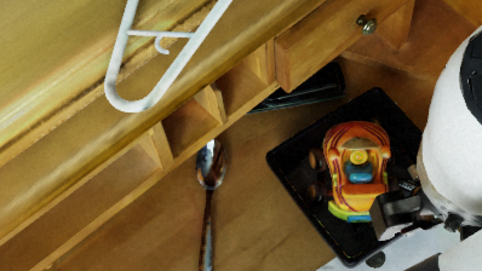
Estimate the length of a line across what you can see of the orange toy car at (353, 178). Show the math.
Actual span ≈ 12.0 cm
Opposite edges: (353, 121), (353, 222)
Span in the image = 222 - 121 = 101 px
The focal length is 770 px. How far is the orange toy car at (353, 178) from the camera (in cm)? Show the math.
Depth = focal length × actual span / span in the image = 770 × 12.0 / 101 = 91.5 cm
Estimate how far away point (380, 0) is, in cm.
81.4
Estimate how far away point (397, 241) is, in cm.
90.2
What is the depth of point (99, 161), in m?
0.57
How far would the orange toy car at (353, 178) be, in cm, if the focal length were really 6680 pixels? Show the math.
Depth = focal length × actual span / span in the image = 6680 × 12.0 / 101 = 793.7 cm
